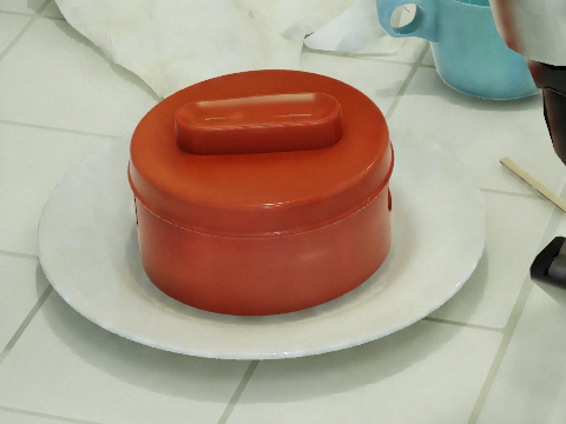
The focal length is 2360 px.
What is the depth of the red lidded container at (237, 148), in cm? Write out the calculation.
Physical size ≈ 11.7 cm
Edges: (133, 192), (390, 192)
Size in the image = 390 − 133 = 257 px
Distance = focal length × physical size / size in the image = 2360 × 11.7 / 257 = 107.4 cm
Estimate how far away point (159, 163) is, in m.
1.064
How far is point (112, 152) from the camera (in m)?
1.160
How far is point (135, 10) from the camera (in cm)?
129.1
